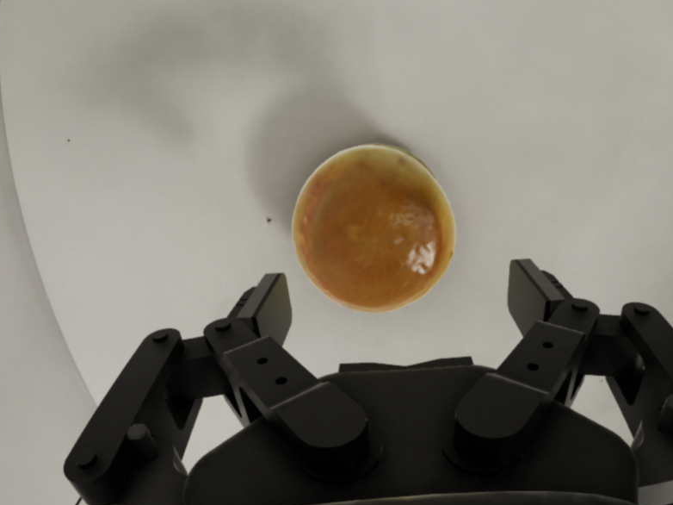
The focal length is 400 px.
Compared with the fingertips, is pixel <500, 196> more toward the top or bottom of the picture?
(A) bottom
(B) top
B

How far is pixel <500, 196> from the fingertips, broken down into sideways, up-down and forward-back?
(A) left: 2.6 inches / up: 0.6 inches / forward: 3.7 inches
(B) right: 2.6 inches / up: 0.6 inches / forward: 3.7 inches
B

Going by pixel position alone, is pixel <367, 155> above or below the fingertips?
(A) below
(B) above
B

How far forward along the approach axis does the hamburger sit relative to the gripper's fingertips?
1.2 inches.

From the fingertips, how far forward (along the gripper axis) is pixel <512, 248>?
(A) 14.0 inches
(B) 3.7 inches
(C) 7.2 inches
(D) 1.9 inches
B

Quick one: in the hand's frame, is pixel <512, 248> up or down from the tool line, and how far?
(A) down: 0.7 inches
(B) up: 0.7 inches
A

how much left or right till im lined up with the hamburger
Left: 0.6 inches.

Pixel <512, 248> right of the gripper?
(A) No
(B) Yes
B

